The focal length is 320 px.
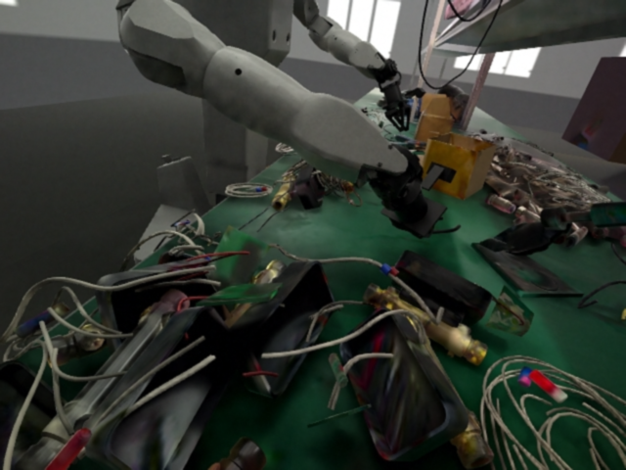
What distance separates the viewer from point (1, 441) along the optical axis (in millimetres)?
250

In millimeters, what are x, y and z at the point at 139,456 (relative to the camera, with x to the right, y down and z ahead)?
(-125, 160, 232)

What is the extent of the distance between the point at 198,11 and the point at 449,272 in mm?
927

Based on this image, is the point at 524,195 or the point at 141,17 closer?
the point at 141,17

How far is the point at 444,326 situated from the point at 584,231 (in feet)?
1.990

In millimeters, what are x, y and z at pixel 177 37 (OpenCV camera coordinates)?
(-198, -288, 471)

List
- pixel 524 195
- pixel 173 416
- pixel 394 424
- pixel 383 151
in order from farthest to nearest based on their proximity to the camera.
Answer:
pixel 524 195 > pixel 383 151 > pixel 394 424 > pixel 173 416

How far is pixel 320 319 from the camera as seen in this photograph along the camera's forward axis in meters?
0.406

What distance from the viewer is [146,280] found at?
0.285 m

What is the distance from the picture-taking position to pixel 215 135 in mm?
1023

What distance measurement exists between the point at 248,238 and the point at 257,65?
0.272 metres

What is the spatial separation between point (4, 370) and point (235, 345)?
0.187m

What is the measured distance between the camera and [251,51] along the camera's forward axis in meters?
0.882

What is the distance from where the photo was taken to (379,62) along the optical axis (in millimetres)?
1114

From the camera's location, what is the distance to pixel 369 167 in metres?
0.468

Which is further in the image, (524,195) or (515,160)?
(515,160)

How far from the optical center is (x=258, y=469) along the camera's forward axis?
26.0 centimetres
